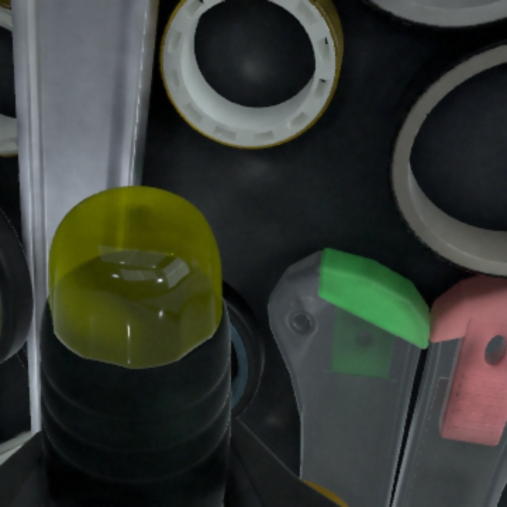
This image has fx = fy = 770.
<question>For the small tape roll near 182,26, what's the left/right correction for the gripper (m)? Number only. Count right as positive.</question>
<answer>0.009</answer>
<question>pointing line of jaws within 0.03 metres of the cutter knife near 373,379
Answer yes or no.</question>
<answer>no</answer>
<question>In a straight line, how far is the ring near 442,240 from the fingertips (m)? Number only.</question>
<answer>0.075</answer>
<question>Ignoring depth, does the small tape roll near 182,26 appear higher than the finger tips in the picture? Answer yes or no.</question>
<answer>yes</answer>
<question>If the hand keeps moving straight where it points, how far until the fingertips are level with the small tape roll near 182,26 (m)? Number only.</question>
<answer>0.032</answer>
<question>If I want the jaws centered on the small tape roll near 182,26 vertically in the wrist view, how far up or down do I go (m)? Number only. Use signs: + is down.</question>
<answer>-0.077</answer>
